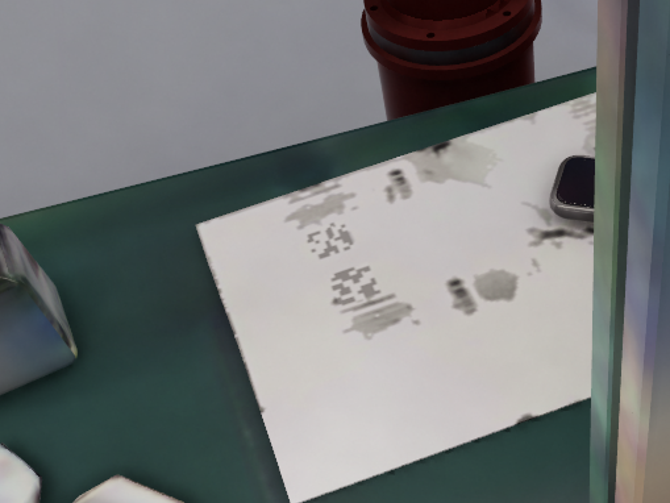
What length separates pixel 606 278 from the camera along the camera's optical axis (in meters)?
0.309

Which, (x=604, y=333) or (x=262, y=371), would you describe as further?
(x=262, y=371)

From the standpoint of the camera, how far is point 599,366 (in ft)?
1.134

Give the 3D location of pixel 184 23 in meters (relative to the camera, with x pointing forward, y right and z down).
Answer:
(2.150, -0.293, -0.445)

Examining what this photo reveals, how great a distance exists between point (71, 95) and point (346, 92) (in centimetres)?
52.3

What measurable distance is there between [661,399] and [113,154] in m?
1.698

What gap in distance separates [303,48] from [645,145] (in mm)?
1832

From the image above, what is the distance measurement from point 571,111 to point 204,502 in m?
0.312

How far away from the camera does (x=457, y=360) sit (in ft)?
1.797

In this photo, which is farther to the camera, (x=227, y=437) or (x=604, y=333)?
(x=227, y=437)

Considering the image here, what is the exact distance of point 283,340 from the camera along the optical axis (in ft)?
1.881

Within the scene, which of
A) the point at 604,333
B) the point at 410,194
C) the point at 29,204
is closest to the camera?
the point at 604,333

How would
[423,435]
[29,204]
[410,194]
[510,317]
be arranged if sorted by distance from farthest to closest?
[29,204] → [410,194] → [510,317] → [423,435]

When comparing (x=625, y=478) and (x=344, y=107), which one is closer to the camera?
(x=625, y=478)

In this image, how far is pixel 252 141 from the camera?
1886mm

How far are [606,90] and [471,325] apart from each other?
0.307 m

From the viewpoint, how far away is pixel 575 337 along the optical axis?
0.545 meters

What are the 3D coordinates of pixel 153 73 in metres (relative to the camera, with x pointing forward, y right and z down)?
(2.059, -0.339, -0.332)

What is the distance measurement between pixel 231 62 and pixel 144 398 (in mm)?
1539

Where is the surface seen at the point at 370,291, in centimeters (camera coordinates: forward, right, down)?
(58.6, 1.9, 2.1)

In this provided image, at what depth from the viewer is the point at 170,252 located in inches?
24.88

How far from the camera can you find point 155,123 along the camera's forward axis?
196.0 centimetres

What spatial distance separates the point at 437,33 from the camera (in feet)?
2.729
